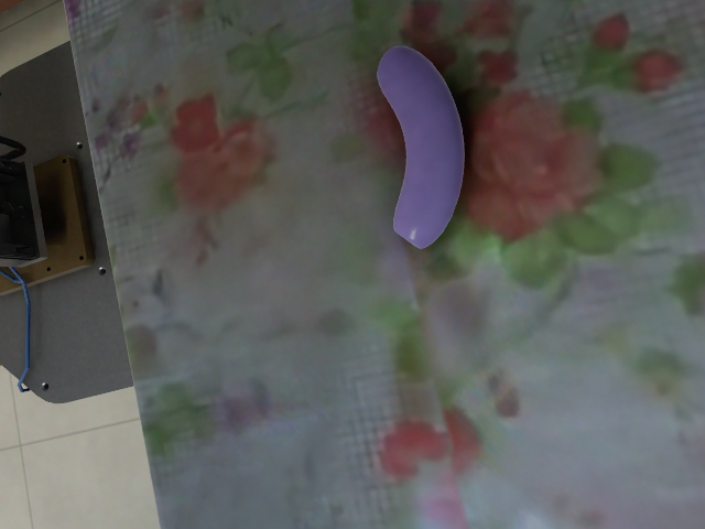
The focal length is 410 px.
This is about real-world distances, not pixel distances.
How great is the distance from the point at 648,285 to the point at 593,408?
4.3 cm

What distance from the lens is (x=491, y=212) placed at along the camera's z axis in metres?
0.142

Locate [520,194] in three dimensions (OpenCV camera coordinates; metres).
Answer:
(0.058, -0.024, 0.140)

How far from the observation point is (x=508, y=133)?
14.2 cm

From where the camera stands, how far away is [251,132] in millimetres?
166

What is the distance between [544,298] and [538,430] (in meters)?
0.044

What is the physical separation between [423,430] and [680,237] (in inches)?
4.09

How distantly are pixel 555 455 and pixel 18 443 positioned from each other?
4.700 feet

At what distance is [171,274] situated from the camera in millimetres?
170

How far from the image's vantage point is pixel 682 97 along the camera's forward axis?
0.431ft

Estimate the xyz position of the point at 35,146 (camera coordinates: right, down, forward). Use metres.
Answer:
(-0.491, -0.184, 0.620)

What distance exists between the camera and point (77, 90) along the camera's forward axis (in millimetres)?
607

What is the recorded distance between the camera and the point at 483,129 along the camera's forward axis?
144 millimetres

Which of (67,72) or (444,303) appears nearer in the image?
(444,303)

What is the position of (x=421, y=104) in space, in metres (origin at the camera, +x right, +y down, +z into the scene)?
(0.022, -0.051, 0.130)

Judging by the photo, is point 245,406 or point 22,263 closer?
point 245,406

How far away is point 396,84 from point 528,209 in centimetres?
6.1

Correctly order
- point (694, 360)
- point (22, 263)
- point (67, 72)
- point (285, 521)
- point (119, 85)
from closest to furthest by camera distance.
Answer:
point (694, 360) → point (285, 521) → point (119, 85) → point (22, 263) → point (67, 72)

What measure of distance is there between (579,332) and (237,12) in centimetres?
18.2

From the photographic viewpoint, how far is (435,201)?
0.127 meters

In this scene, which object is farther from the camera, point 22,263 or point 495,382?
point 22,263

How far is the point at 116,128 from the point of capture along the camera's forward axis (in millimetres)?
181

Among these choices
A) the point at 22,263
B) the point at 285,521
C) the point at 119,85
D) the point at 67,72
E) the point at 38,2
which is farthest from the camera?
the point at 38,2
